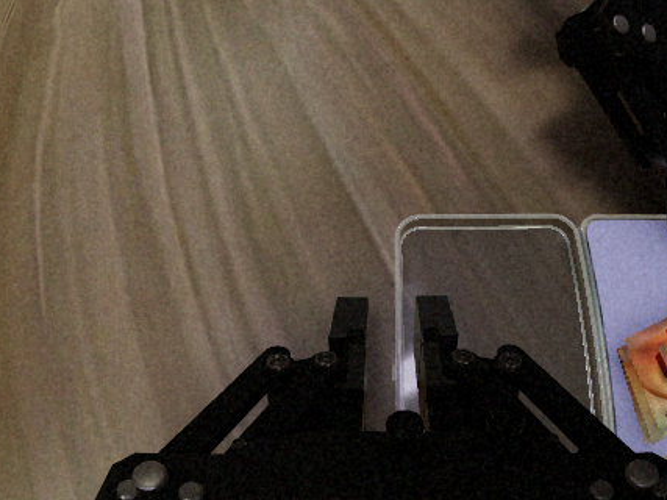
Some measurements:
Q1. is pixel (x=27, y=319) behind pixel (x=103, y=175) depth-wise
Answer yes or no.
A1. No.

Q2. For this image, is pixel (x=44, y=99) less than 4.5 inches away from the camera? Answer yes or no.
A2. No.

Q3. I need to know: is pixel (x=183, y=367) over 6.6 inches from the camera? Answer yes or no.
A3. No.

Q4. How far off is pixel (x=308, y=267) from whoever took this picture? Round it.
A4. Approx. 5 inches.

Q5. closer one? pixel (x=338, y=444) / pixel (x=82, y=235)
A5. Pixel (x=338, y=444).

Q6. how far is pixel (x=82, y=235) from pixel (x=44, y=99) in real life
Round it.
A6. Approx. 4 inches.

Q7. If you measured straight from pixel (x=27, y=319) to pixel (x=308, y=267) with a ruler, what would you get? Round it.
A7. Approx. 4 inches.

